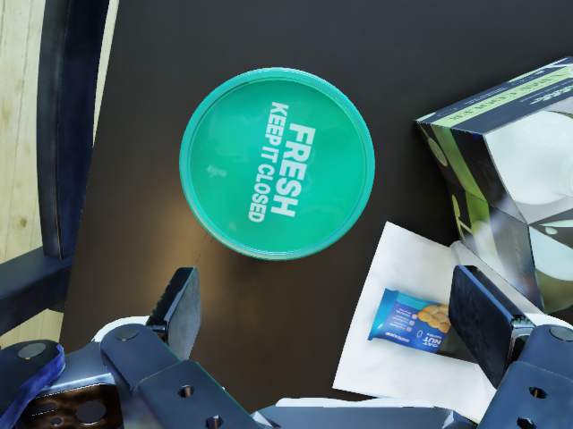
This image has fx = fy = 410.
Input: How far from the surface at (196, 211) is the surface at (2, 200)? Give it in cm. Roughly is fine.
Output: roughly 115 cm
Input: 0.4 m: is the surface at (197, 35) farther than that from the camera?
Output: no
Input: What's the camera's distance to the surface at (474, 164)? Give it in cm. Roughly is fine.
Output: I'd estimate 22 cm.
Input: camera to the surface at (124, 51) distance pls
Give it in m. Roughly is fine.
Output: That's 0.29 m.
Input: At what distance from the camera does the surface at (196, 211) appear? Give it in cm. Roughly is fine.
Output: About 19 cm.
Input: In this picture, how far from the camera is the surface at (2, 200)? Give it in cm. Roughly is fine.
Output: 109 cm from the camera.
